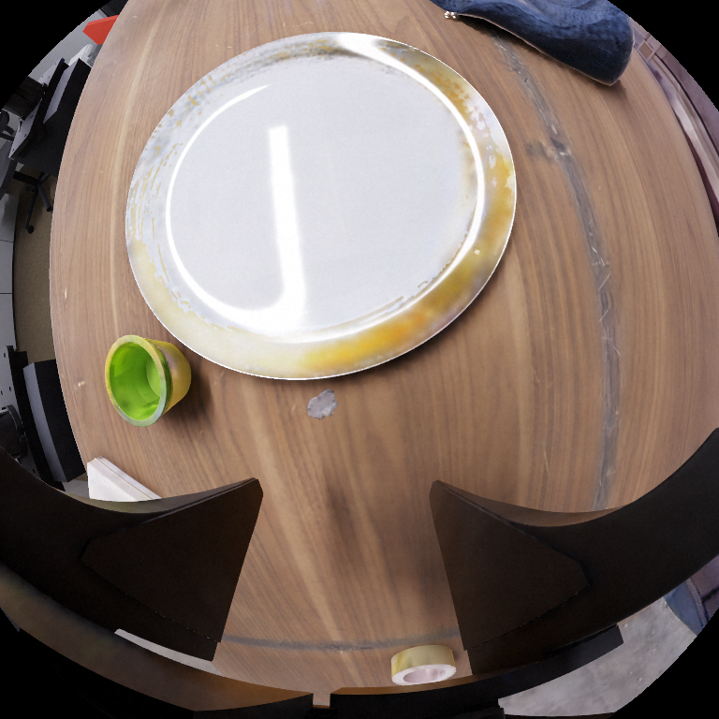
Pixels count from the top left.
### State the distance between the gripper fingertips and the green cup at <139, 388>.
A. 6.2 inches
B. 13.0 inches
A

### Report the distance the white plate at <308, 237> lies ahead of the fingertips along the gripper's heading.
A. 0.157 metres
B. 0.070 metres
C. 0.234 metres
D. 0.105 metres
D

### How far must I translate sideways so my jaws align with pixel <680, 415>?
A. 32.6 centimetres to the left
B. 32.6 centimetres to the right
B

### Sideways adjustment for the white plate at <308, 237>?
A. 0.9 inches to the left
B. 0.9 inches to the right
A

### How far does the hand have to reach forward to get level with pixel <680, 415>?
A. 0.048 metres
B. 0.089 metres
A

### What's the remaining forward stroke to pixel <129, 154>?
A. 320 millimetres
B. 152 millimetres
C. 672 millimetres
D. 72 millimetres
B

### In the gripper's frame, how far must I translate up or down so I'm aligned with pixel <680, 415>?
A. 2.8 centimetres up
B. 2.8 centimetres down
B

